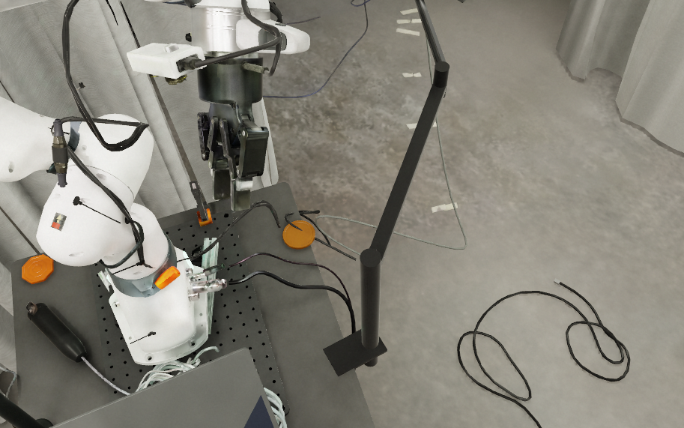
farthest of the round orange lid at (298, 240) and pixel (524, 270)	Pixel (524, 270)
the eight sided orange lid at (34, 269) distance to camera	1.4 meters
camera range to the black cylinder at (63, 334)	1.3 meters
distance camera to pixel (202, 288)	1.2 meters
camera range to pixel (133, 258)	1.1 meters
